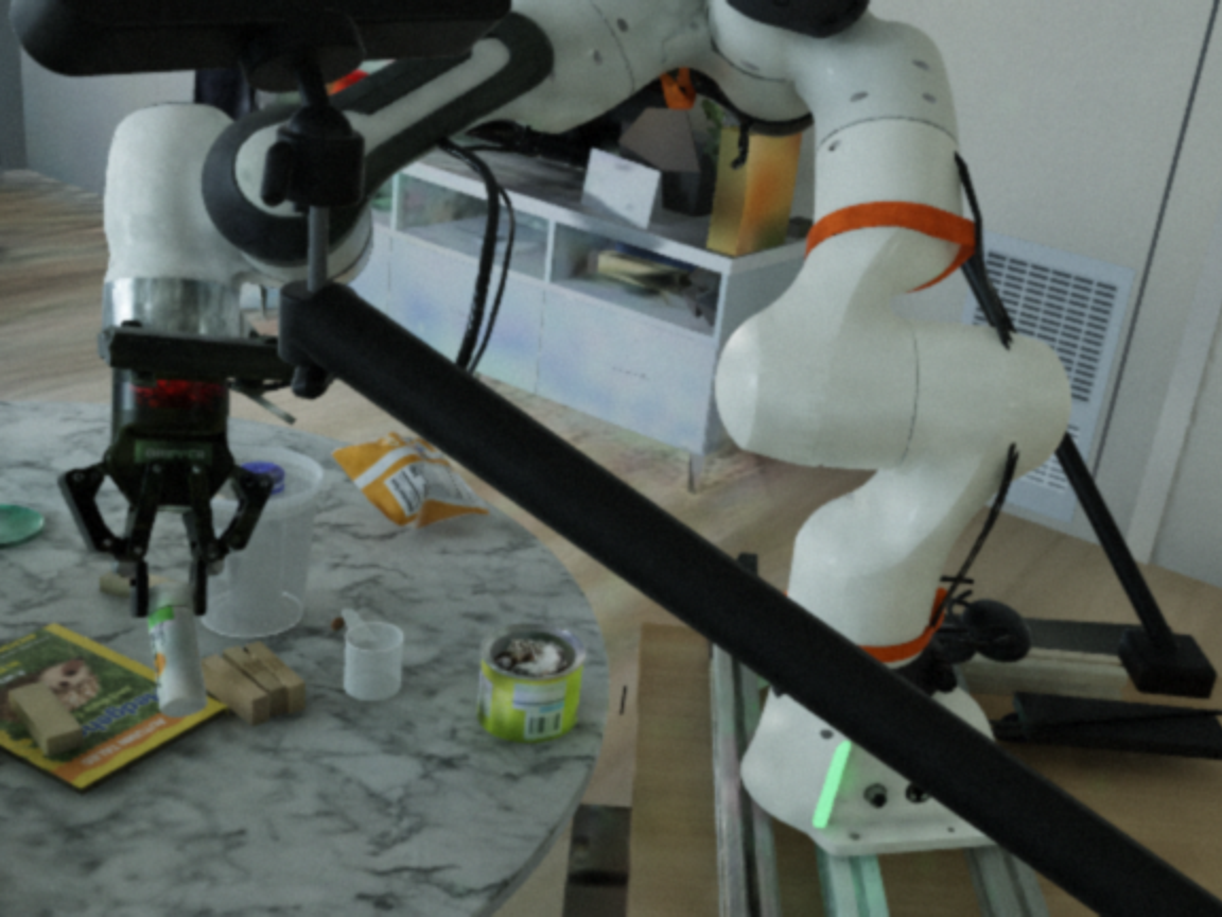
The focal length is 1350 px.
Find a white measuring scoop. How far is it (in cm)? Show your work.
Position in the image: (380, 661)
Edge pixels: (372, 622), (372, 699)
Size in pixels = 699 - 622 = 77 px
Physical size ≈ 6.6 cm
Distance from the camera = focal length × physical size / size in pixels = 1350 × 6.6 / 77 = 115.7 cm
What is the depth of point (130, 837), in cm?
92.5
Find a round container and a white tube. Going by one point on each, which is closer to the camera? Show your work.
Round container: at (510, 699), depth ≈ 107.9 cm
White tube: at (168, 642), depth ≈ 90.4 cm
Comparison: 90.4 < 107.9
Closer to the camera: white tube
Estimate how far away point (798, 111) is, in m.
1.097
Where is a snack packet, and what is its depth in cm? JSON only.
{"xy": [402, 461], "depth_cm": 135.8}
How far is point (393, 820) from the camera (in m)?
0.984
